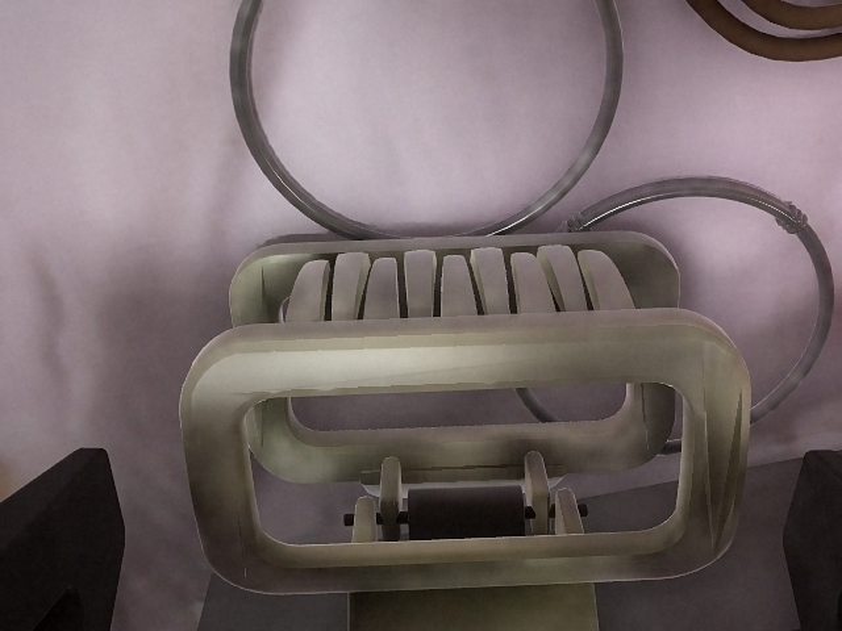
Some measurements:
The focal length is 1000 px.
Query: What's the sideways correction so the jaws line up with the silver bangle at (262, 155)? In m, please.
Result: Just about 0.023 m to the left.
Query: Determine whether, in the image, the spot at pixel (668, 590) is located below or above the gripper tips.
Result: The spot at pixel (668, 590) appears below the gripper tips in the image.
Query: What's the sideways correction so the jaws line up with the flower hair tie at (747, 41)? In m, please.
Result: Just about 0.034 m to the right.
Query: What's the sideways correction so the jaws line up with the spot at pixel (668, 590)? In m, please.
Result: Just about 0.029 m to the right.
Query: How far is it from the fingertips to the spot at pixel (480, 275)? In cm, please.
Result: Around 2.4 cm to the spot at pixel (480, 275).
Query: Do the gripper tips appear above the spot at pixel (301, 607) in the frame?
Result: Yes.
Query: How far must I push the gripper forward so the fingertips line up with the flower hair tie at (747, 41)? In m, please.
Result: Roughly 0.031 m.
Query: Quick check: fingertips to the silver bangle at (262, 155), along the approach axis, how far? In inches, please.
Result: The silver bangle at (262, 155): 1.1 in.
